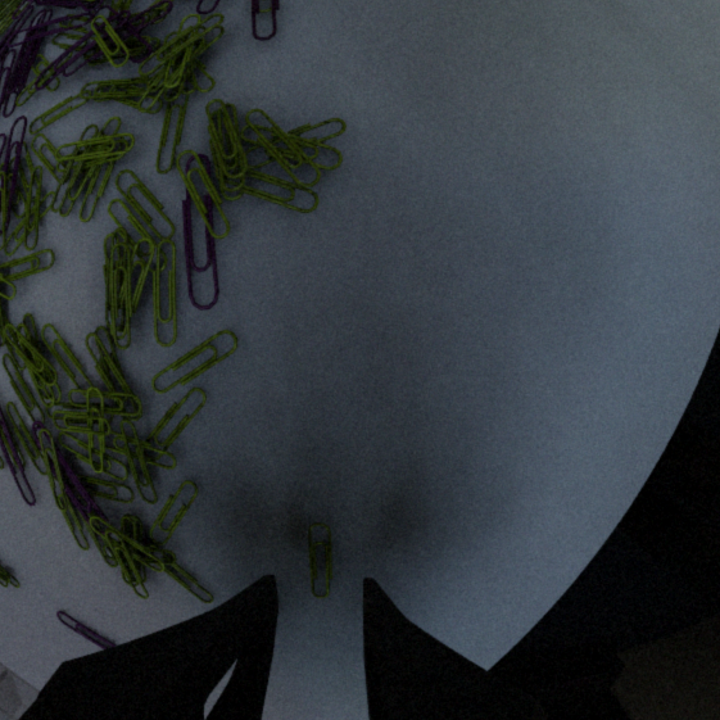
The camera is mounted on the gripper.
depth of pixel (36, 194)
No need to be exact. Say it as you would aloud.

Ten centimetres

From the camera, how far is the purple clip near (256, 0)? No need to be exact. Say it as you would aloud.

Nine centimetres

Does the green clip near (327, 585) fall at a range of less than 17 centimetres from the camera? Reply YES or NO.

YES

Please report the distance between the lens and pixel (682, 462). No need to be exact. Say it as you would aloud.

Thirty centimetres

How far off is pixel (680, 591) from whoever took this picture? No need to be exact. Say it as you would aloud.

One hundred two centimetres

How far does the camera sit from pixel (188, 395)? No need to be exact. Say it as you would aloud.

Eleven centimetres

